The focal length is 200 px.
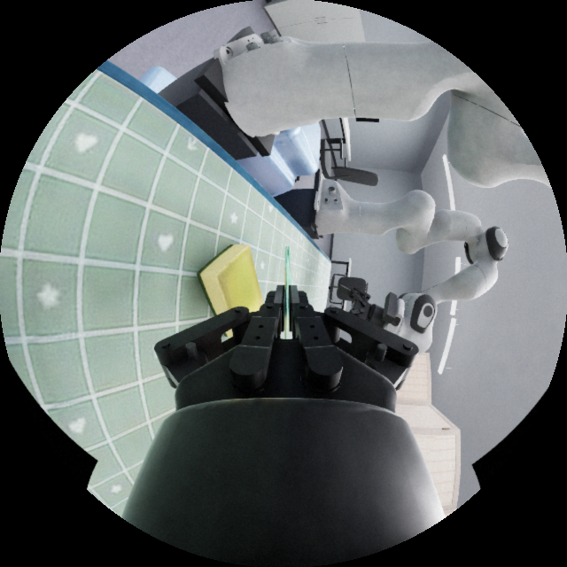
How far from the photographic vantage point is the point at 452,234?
0.464 m

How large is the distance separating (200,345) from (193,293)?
11.3 centimetres

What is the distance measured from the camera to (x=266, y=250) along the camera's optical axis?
0.327 m

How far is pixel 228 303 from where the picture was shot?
0.198m

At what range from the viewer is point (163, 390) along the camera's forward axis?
0.487ft

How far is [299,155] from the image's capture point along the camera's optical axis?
40.2cm

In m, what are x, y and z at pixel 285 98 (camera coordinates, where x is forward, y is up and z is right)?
(0.148, 0.203, 0.002)

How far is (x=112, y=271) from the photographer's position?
0.102 meters

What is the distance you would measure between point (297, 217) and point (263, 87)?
47.7cm

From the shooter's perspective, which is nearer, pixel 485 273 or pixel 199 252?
pixel 199 252

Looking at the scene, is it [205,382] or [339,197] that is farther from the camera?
[339,197]

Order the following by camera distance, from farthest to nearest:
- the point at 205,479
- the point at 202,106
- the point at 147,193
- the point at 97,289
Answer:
the point at 202,106
the point at 147,193
the point at 97,289
the point at 205,479

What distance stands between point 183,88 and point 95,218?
22.6 centimetres

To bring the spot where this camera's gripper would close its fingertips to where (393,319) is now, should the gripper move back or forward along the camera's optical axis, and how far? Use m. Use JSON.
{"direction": "forward", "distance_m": 0.275}

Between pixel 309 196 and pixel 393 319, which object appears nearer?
pixel 393 319

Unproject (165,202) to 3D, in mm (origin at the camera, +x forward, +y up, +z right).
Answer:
(136, 69, -100)

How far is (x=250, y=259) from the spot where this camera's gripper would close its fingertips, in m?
0.093

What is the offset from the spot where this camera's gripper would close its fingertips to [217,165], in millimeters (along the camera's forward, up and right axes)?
(27, 145, -76)

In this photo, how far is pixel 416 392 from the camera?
1.107m

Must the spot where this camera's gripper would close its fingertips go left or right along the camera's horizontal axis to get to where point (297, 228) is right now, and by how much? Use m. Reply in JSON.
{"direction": "right", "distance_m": 0.031}

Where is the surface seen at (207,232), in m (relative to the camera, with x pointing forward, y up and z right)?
(0.193, 0.054, -0.080)

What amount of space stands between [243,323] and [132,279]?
0.097m

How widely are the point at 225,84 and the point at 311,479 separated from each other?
0.930 ft

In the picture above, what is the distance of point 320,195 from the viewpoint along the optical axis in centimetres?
59.0

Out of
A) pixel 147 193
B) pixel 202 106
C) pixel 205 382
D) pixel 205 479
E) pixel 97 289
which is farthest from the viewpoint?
pixel 202 106

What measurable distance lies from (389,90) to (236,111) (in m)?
0.170

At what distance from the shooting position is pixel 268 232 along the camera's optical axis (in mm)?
327
